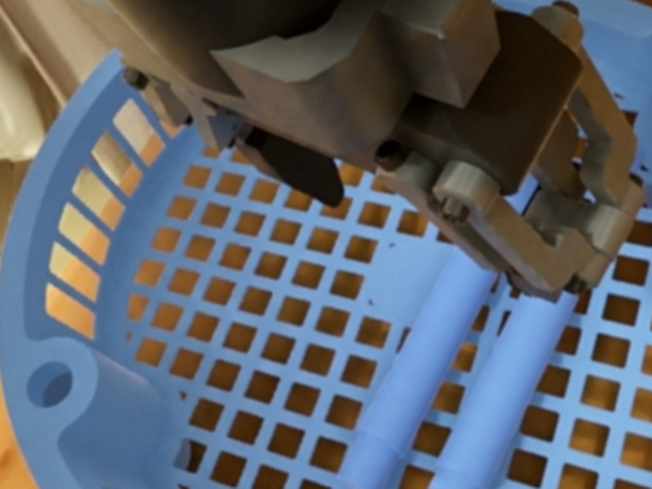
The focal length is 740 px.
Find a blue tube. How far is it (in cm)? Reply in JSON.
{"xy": [381, 440], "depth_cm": 28.7}
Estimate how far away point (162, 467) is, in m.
0.320
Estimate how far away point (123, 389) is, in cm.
29.6
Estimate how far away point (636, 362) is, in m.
0.300
